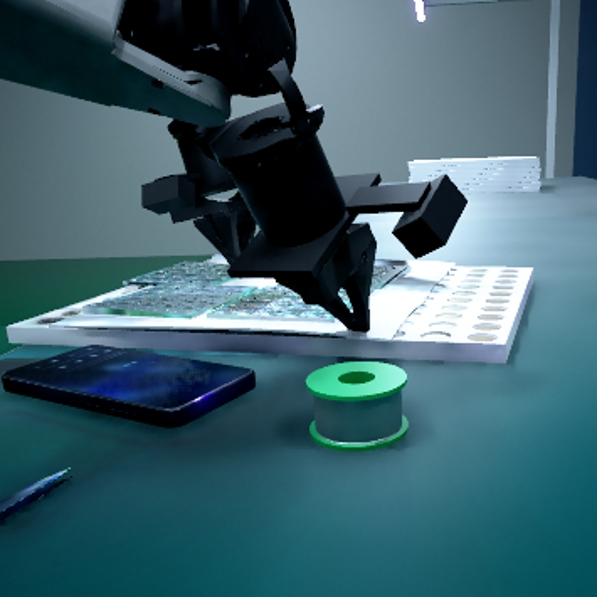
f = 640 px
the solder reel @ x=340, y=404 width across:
2 inches.
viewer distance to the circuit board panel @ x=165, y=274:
28 inches.
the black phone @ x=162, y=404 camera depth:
14 inches.
